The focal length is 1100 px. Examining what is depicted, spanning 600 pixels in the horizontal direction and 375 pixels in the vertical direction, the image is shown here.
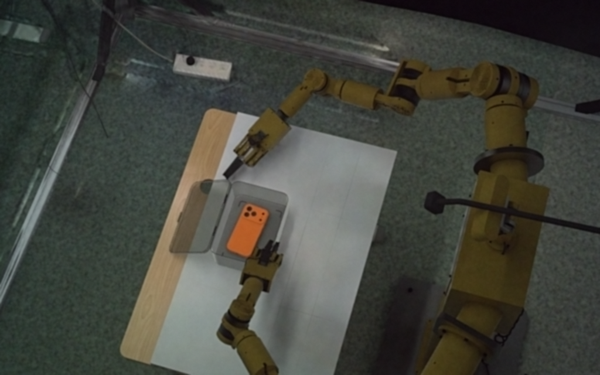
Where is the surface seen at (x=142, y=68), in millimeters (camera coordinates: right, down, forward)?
(-588, -446, 4107)

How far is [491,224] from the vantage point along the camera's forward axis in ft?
7.869

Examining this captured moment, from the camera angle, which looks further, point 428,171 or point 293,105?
point 428,171

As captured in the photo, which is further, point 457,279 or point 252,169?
point 252,169

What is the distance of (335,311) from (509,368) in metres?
0.829

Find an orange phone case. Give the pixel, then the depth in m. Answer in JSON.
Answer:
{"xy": [241, 246], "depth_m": 3.147}

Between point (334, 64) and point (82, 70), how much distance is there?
942 mm

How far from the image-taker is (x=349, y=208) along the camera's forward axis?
320.0cm

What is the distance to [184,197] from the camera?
10.651ft

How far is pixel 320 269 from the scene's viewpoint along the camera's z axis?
3.131m

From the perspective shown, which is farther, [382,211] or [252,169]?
[382,211]

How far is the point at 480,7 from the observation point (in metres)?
3.882

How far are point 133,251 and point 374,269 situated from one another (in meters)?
0.840

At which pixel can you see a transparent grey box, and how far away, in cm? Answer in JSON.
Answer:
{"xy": [205, 209], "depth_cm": 316.9}

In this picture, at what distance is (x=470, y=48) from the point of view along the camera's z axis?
4.104m

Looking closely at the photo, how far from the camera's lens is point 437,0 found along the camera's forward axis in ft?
12.856

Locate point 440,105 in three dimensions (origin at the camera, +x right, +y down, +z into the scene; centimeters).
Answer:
(51.3, -30.1, 401.8)

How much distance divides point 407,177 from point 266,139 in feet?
2.932

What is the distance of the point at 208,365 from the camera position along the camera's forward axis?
3.032 metres

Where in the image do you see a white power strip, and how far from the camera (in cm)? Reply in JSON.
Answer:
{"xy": [207, 72], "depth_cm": 405.8}
